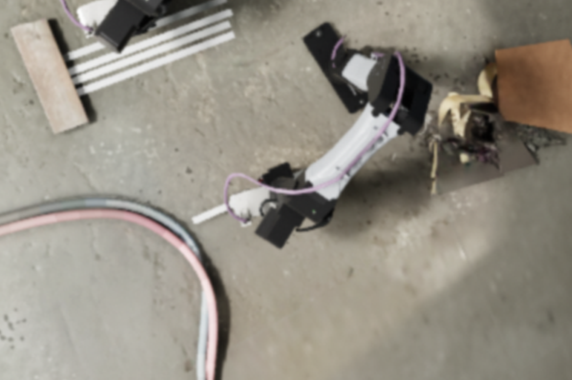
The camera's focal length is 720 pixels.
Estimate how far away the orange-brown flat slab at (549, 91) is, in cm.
171.0
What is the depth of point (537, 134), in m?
1.691
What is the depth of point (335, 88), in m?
1.562
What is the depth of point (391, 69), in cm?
116.1
